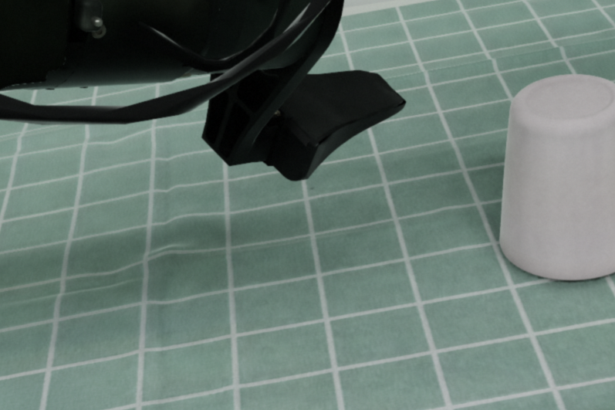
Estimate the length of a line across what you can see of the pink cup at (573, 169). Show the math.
True size ≈ 10.2 cm
Opposite edges: (573, 74), (573, 280)
Size in pixels = 280 - 74 = 206 px
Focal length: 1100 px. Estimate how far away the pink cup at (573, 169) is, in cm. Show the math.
Depth = focal length × true size / size in pixels = 1100 × 10.2 / 206 = 54.5 cm
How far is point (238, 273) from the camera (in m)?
0.593
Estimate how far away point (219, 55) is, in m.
0.351
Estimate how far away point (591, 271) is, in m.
0.543
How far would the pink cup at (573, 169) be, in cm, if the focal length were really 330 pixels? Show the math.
Depth = focal length × true size / size in pixels = 330 × 10.2 / 206 = 16.3 cm
